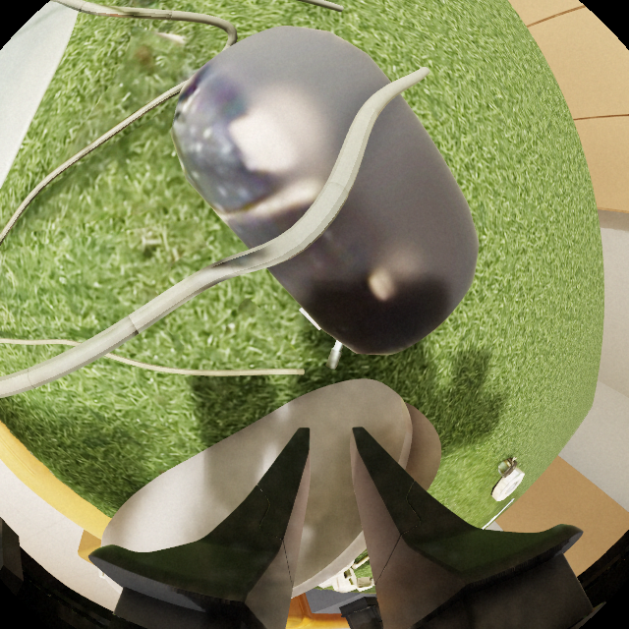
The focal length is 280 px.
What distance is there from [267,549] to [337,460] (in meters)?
0.083

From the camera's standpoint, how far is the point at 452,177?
11.0 cm

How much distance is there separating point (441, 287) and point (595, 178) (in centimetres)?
169.0

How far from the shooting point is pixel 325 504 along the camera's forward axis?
104 mm

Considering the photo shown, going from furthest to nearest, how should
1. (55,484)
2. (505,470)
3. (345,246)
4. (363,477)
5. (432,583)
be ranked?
(505,470) → (55,484) → (345,246) → (363,477) → (432,583)

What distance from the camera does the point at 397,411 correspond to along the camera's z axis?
12.5cm

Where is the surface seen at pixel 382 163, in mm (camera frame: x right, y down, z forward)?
(25, -54, 90)

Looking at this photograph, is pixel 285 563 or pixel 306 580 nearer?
pixel 285 563

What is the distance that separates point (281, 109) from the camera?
7.6cm

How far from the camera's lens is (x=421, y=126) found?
0.099 m

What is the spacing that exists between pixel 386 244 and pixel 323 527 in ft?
0.388

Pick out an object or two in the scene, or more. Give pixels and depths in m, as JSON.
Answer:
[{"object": "power cord", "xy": [326, 209], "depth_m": 0.059}, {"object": "thin beige wire", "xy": [286, 371], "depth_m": 0.148}]

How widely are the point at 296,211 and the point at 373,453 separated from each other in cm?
8.2

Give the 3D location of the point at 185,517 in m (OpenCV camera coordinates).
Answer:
(-0.073, 0.114, 0.119)

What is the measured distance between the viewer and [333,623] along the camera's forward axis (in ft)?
1.989

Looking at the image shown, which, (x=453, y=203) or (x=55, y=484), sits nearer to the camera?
(x=453, y=203)

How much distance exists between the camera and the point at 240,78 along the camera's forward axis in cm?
7.1

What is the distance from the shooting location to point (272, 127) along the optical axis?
78 millimetres
